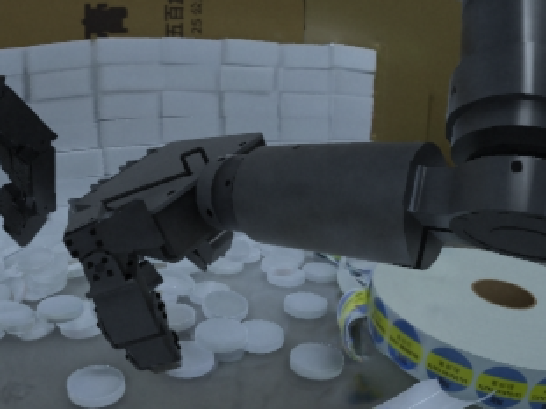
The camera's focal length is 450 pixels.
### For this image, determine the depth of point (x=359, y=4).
Looks like 37.9 inches.

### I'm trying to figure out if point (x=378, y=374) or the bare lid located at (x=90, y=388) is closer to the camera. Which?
I'd say the bare lid located at (x=90, y=388).

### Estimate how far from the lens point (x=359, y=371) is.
It's roughly 15.7 inches from the lens.

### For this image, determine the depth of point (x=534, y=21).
5.1 inches or so.

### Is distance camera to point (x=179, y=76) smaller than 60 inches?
Yes.

